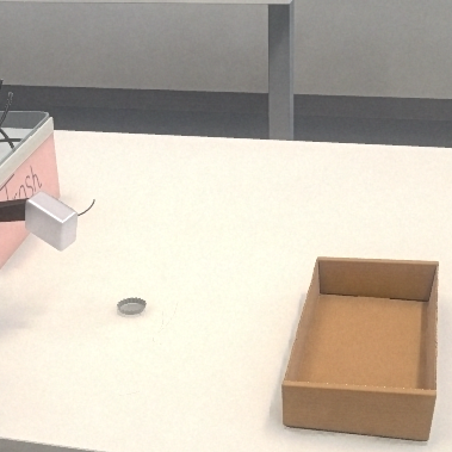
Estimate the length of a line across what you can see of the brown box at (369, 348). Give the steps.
True span ≈ 12.6 cm
Edges: (293, 345), (437, 351)
Span in pixels = √((437 - 293)² + (351 - 345)²) = 144 px
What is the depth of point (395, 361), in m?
0.969
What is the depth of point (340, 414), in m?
0.867
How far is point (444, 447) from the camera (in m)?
0.852
